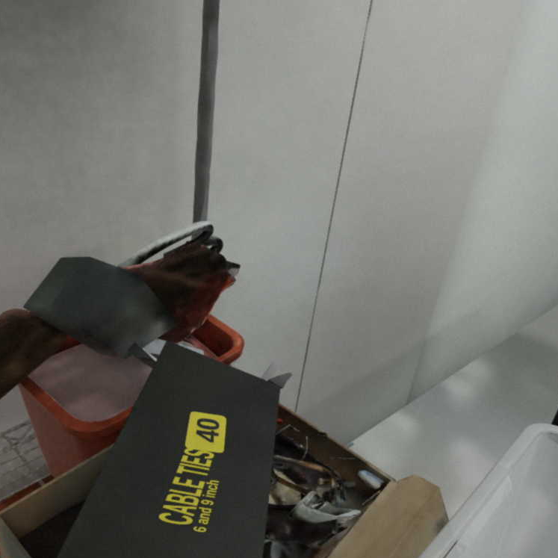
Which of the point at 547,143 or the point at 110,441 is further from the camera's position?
the point at 547,143

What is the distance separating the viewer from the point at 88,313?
22.98 inches

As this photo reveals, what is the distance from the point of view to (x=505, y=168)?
74.31 inches

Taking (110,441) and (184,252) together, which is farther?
(184,252)

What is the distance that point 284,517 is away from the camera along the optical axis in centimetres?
56.2

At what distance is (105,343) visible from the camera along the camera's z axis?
2.028ft

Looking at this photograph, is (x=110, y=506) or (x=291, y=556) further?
(x=291, y=556)

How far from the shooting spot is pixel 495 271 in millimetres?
2235

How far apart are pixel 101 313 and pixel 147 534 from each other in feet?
0.85

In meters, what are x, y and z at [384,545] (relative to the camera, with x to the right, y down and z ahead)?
(0.098, 0.251, 0.519)

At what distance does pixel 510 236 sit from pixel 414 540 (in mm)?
1851

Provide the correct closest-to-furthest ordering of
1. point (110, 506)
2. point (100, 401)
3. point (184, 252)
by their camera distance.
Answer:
1. point (110, 506)
2. point (100, 401)
3. point (184, 252)

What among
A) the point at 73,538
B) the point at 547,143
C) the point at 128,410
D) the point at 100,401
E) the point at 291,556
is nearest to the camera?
the point at 73,538

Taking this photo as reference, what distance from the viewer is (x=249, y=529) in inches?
17.77

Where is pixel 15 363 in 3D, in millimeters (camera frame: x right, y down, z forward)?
(-292, 94, 586)

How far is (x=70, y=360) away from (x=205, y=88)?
1.451ft

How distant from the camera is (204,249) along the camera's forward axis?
0.73 metres

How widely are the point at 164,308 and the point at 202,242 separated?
136 mm

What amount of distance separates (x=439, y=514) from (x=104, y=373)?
1.404 ft

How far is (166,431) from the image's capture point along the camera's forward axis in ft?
1.61

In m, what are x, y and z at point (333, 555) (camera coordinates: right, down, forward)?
(0.047, 0.243, 0.483)

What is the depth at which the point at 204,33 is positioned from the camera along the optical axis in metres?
0.79

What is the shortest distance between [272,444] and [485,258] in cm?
177.0
